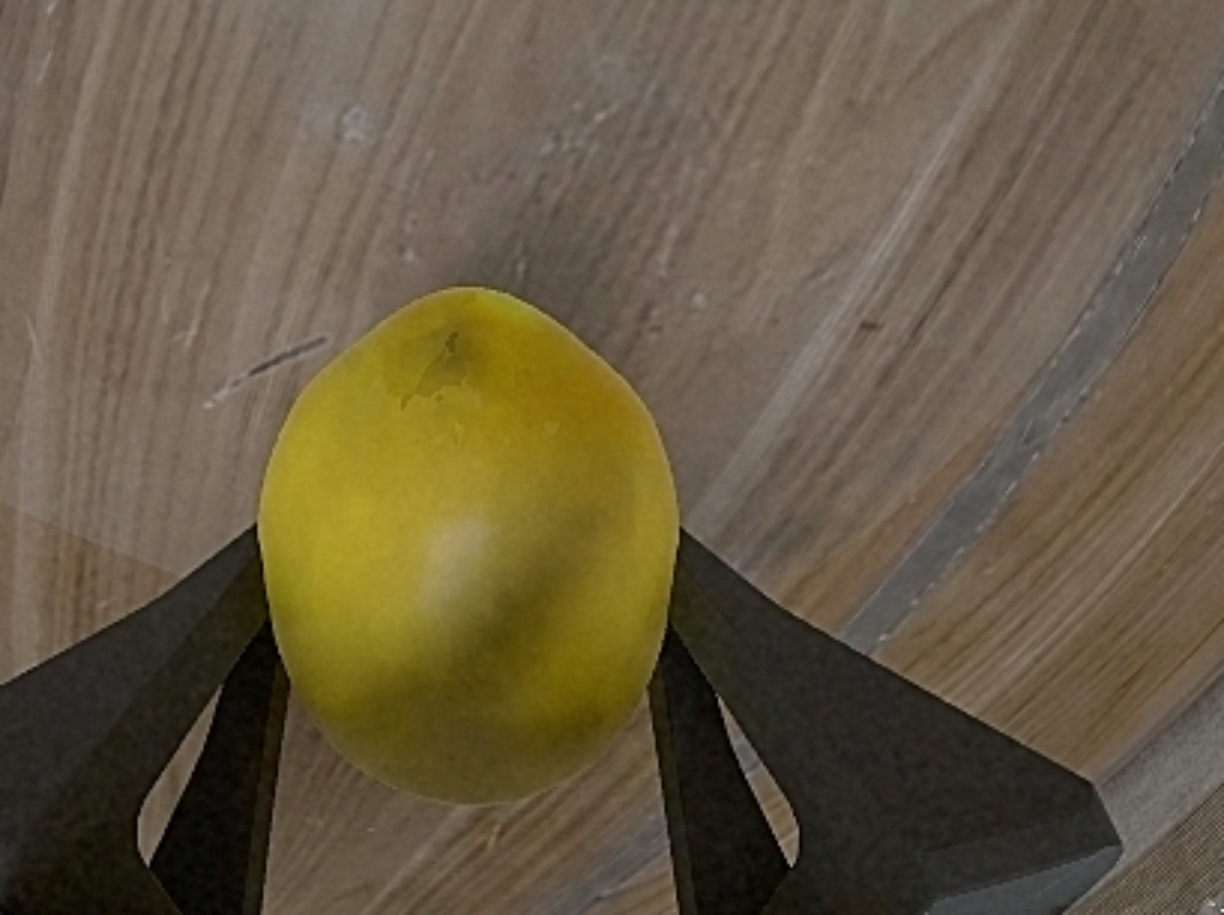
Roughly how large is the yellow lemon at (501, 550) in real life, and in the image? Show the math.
Actual size ≈ 4.9 cm
Edge pixels: (258, 516), (672, 575)
Size in pixels = √((672 - 258)² + (575 - 516)²) = 418 px
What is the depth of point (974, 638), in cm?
25.3
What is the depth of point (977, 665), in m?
0.262
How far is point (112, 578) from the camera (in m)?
0.220
